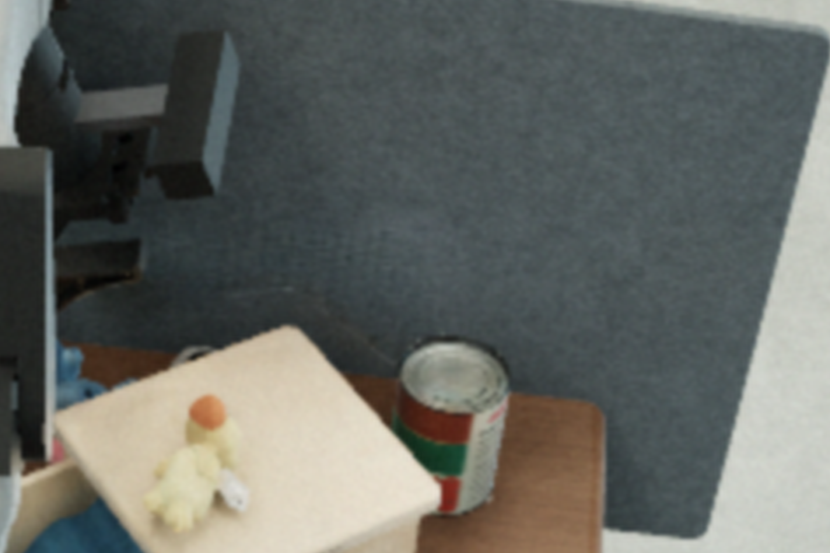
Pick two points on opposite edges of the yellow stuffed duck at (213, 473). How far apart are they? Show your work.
Real span ≈ 4.2 cm
Opposite edges: (175, 452), (248, 493)
Span in the image = √((248 - 175)² + (493 - 452)²) = 84 px
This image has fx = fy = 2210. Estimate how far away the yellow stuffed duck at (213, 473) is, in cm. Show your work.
Depth = focal length · real span / span in the image = 2210 · 4.2 / 84 = 110.5 cm
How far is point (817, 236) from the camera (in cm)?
253.1
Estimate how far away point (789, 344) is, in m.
2.39
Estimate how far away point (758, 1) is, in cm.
288.3
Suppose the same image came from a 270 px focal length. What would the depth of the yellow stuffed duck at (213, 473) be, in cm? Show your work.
Depth = focal length · real span / span in the image = 270 · 4.2 / 84 = 13.5 cm
